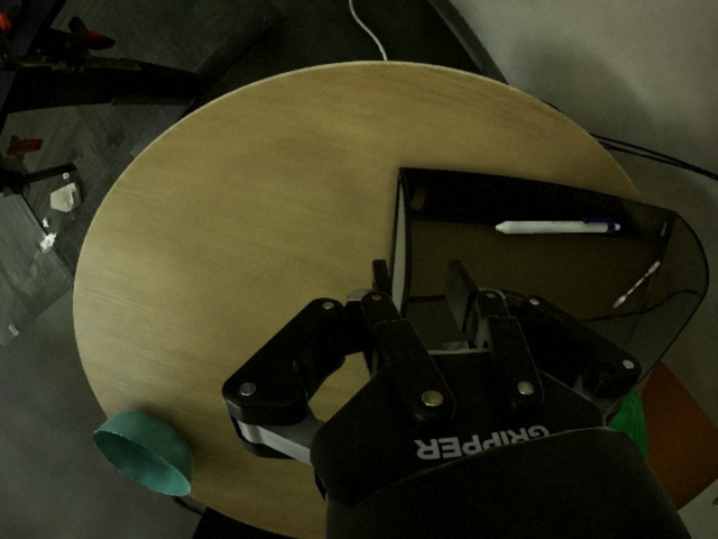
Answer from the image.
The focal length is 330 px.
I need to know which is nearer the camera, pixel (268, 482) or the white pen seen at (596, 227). The white pen seen at (596, 227).
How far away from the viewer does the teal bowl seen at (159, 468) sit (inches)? Somewhere near 16.1 inches.
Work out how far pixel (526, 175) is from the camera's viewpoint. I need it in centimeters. It's 24.1 centimeters away.
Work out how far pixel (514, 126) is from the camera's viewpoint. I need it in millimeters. It's about 224 millimeters away.
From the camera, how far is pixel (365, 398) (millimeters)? 82 millimeters from the camera.
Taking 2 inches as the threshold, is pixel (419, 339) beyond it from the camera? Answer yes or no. yes
